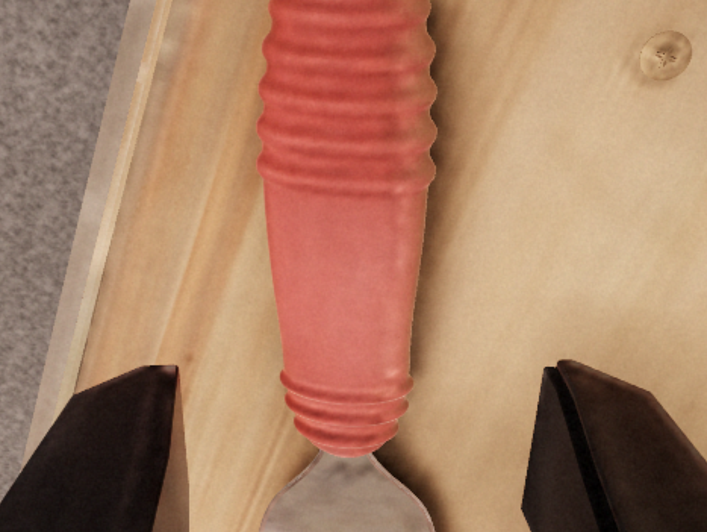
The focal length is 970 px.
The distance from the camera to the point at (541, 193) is 14.6 cm.
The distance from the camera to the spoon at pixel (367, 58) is 12.0 cm.
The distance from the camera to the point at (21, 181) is 81.2 cm.
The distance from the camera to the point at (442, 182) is 14.5 cm.
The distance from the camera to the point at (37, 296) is 87.3 cm.
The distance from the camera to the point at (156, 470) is 9.6 cm.
